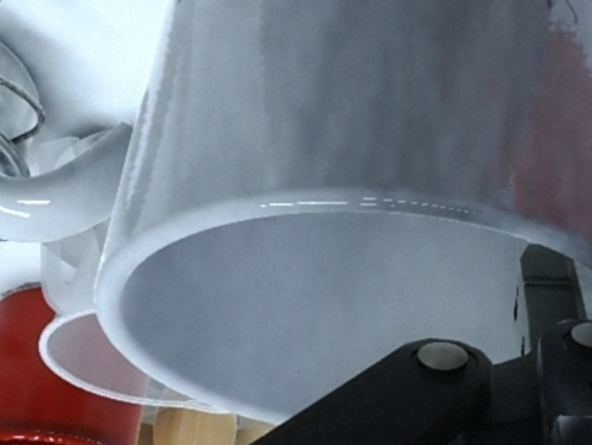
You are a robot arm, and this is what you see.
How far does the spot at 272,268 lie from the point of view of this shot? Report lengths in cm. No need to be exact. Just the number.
19
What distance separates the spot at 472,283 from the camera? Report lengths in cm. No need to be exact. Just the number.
19
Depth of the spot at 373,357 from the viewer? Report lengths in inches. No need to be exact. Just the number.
8
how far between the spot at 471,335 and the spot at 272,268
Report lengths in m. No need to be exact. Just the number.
0.04
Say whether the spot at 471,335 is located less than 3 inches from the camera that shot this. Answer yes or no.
no
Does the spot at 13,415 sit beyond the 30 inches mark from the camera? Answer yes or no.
no
